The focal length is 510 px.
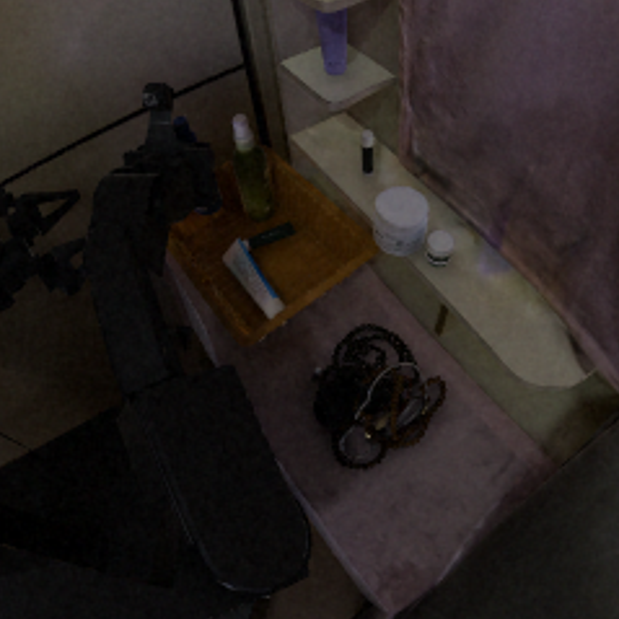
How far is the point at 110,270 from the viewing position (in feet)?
1.295

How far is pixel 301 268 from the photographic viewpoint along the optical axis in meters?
0.687

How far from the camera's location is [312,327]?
645 mm

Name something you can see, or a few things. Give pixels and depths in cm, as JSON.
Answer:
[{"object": "pinkish-purple cloth", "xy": [609, 16], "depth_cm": 25.5}, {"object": "dark bead necklace", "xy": [353, 353], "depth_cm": 61.3}, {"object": "green oil bottle", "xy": [249, 182], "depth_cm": 65.4}]

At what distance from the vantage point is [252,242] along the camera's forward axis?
27.31 inches

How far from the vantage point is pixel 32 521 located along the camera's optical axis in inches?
31.17

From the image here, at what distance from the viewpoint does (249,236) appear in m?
0.721

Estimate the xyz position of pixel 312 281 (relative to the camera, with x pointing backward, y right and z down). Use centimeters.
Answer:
(-67.7, 0.3, -3.8)

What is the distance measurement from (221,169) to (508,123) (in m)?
0.434

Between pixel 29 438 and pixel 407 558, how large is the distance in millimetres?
1209

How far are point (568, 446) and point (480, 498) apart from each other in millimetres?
125

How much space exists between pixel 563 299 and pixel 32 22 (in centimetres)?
74.9

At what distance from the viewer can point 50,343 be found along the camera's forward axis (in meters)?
1.051

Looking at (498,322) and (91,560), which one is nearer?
(498,322)

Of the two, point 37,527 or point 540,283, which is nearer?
point 540,283

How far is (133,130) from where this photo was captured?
0.773m

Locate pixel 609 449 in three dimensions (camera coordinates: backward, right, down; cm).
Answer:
(-41.7, 28.5, 14.4)

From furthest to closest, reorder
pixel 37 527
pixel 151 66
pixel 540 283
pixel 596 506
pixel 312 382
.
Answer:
pixel 37 527
pixel 151 66
pixel 312 382
pixel 540 283
pixel 596 506
